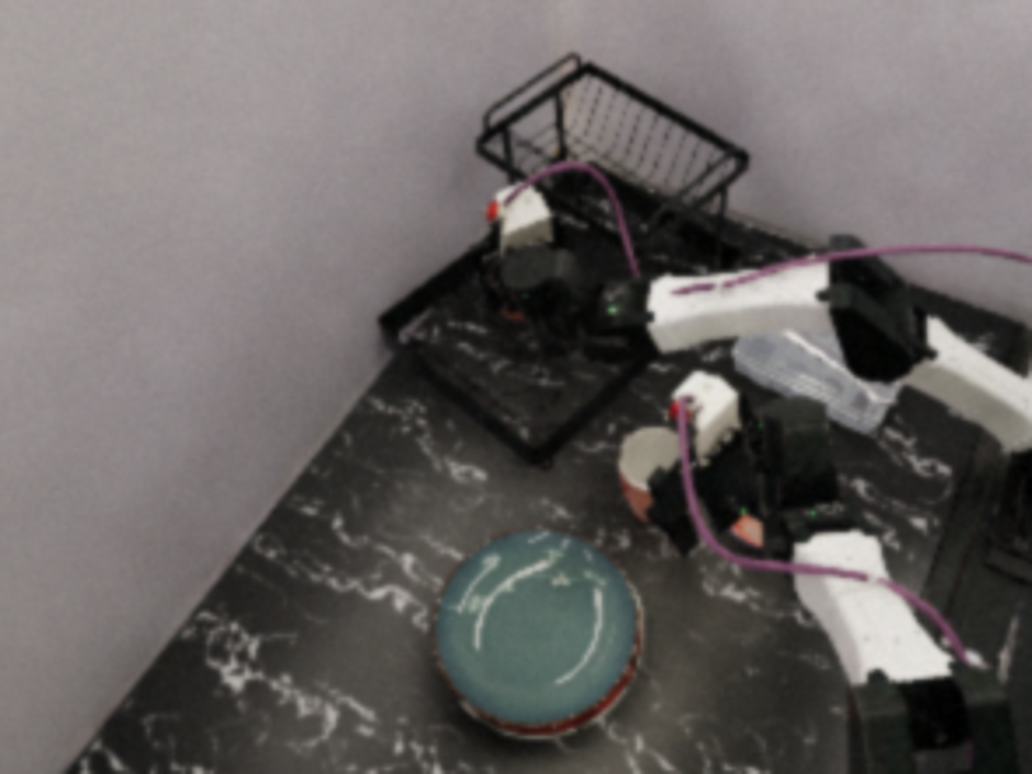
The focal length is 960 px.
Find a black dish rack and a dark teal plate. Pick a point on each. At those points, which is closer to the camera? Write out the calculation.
Black dish rack: at (704, 239), depth: about 131.4 cm
Dark teal plate: at (509, 611), depth: about 100.7 cm
Compare the depths: 100.7 < 131.4
Answer: dark teal plate
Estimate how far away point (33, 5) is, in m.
0.63
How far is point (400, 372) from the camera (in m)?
1.25
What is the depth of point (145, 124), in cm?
75.5
